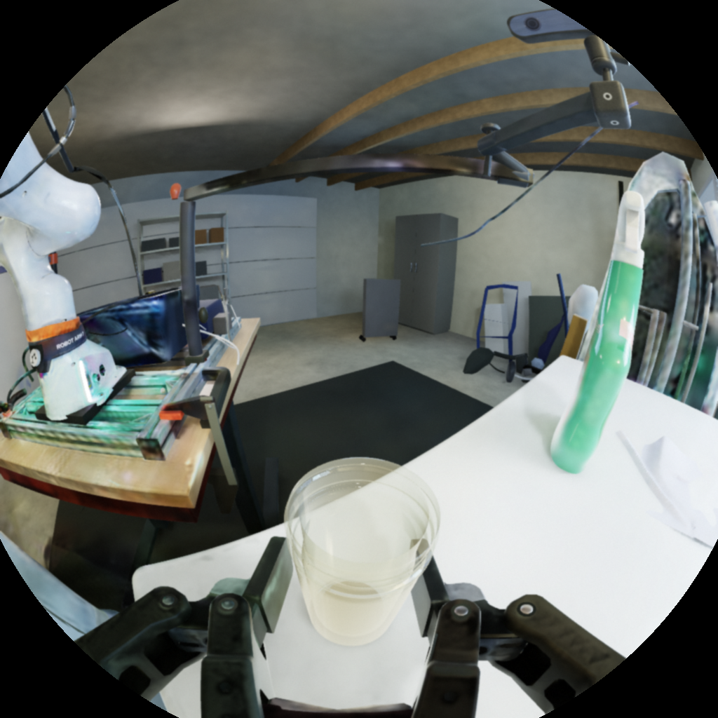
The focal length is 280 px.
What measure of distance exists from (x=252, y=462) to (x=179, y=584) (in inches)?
60.23

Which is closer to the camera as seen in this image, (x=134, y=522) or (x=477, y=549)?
(x=477, y=549)

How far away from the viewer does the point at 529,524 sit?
15.3 cm

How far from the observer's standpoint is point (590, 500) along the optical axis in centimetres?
15.9

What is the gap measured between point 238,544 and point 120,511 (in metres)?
0.354

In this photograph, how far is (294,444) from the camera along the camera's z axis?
65.05 inches

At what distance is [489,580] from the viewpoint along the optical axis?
118 mm

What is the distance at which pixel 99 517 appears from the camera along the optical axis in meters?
0.822

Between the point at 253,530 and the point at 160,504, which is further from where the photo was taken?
the point at 253,530

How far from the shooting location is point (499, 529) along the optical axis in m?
0.153

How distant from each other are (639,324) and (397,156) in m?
0.603

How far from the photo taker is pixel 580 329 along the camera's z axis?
0.542 meters

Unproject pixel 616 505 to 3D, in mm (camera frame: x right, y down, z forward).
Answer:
(229, 131, 144)

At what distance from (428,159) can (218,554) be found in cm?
47.2

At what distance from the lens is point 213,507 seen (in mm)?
1106

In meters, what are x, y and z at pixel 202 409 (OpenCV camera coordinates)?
(-0.234, 0.076, 0.366)

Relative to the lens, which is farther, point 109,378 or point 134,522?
point 134,522
